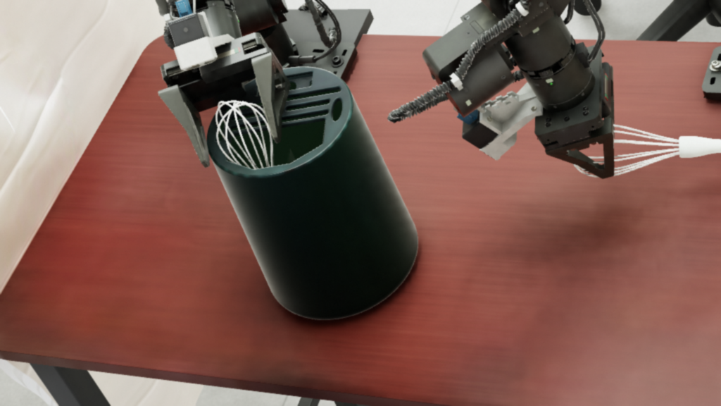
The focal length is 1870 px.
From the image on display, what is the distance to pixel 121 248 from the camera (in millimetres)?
2066

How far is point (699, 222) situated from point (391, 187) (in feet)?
0.996

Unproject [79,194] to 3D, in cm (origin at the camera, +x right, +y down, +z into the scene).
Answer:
(-32.3, -1.0, 215.2)

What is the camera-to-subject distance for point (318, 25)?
6.880 ft

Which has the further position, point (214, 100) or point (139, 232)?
point (139, 232)

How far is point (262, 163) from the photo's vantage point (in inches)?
72.21

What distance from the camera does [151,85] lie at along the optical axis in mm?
2247

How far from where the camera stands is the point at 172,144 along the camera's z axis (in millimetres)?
2160

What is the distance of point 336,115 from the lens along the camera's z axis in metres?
1.884

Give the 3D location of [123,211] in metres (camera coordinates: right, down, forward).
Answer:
(-0.266, 0.009, 2.108)

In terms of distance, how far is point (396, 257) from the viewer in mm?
1872

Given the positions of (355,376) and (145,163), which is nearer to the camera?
(355,376)

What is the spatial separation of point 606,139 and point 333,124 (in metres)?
0.257

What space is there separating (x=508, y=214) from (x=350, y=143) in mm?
226

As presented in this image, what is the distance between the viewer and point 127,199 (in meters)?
2.119

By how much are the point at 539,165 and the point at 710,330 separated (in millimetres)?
300

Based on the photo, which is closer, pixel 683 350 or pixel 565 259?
pixel 683 350

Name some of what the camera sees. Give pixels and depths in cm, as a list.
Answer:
- white whisk [686, 142]: 180.7 cm
